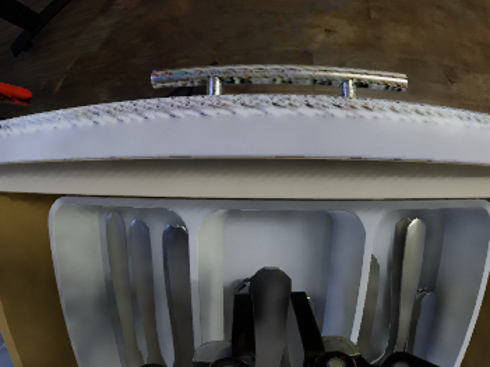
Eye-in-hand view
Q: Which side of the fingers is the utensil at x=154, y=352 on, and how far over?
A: 8.5 cm left.
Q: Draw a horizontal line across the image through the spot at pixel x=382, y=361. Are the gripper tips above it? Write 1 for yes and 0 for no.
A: 1.
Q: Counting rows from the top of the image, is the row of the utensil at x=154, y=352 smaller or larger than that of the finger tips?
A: Larger.
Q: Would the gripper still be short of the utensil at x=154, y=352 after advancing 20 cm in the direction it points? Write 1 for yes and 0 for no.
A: 0
